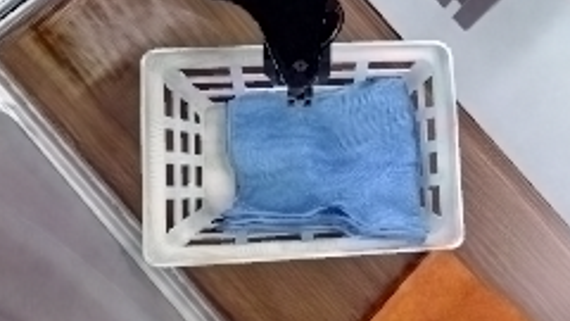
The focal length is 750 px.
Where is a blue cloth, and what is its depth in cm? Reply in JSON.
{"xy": [324, 162], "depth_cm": 40.1}
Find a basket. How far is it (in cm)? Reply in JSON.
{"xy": [167, 255], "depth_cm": 34.2}
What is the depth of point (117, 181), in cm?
39.6
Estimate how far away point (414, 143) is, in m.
0.384
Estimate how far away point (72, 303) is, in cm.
27.3
